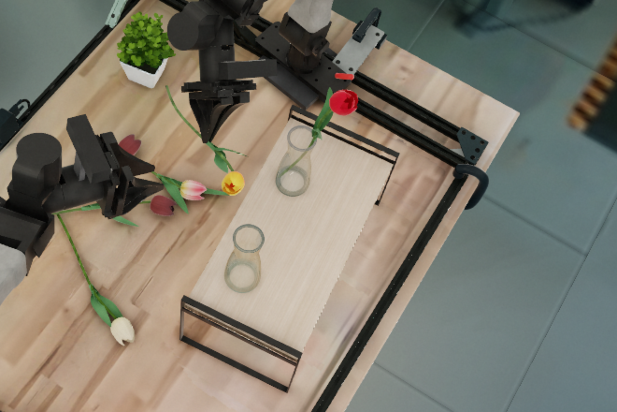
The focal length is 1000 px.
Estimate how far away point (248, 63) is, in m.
1.498
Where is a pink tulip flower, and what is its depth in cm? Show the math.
Location: (188, 189)
Edge pixels: (181, 207), (192, 179)
Apparent size = √((192 − 181)² + (207 − 179)²) = 30 px
Actual size ≈ 5.4 cm
Distance = focal length × actual size / apparent size = 1000 × 5.4 / 30 = 180.0 cm
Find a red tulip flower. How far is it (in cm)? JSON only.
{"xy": [349, 102], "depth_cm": 143.3}
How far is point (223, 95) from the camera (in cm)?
153.6
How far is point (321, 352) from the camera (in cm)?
170.4
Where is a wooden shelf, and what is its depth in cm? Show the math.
Location: (322, 220)
Edge pixels: (232, 219), (341, 272)
Apparent size = √((341 − 232)² + (272 − 219)²) = 121 px
Actual size ≈ 19.7 cm
Distance = focal length × actual size / apparent size = 1000 × 19.7 / 121 = 162.8 cm
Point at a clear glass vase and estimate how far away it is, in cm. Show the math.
Location: (243, 278)
Edge pixels: (229, 256), (260, 260)
Apparent size = √((260 − 229)² + (260 − 256)²) = 31 px
Actual size ≈ 4.8 cm
Distance = focal length × actual size / apparent size = 1000 × 4.8 / 31 = 154.8 cm
